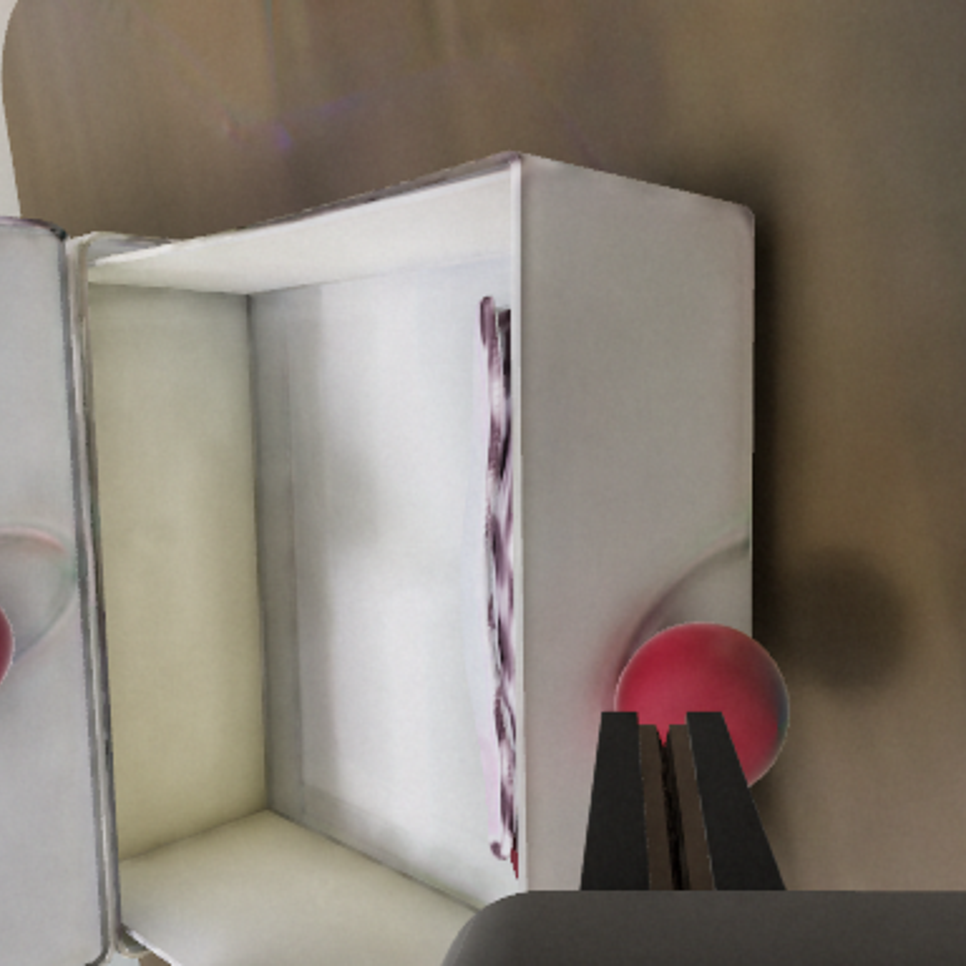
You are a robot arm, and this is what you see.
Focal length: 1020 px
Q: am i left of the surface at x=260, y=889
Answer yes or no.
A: No.
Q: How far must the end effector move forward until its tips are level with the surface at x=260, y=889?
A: 14.3 centimetres.
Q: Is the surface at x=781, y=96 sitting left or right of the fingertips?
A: Right.
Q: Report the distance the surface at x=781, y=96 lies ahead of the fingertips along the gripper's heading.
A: 11.8 centimetres.
